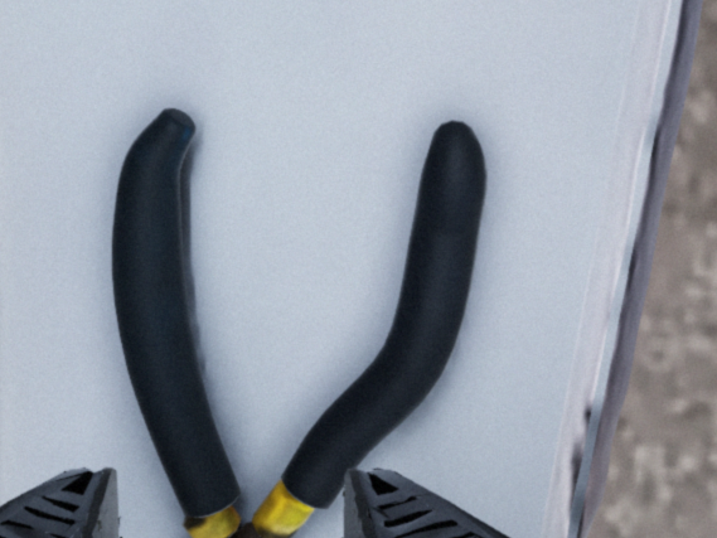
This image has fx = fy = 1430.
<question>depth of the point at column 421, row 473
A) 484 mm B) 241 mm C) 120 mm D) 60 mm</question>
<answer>B</answer>
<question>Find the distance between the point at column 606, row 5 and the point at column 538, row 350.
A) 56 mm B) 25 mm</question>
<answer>A</answer>
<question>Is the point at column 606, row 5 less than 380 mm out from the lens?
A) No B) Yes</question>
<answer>B</answer>
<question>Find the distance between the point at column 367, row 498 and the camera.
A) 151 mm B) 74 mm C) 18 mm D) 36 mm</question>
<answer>A</answer>
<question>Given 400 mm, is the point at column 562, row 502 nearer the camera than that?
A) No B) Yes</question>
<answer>B</answer>
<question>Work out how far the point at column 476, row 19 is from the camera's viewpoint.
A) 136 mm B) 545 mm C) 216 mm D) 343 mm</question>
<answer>C</answer>
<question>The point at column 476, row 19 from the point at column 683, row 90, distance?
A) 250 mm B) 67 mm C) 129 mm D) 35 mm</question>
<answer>D</answer>
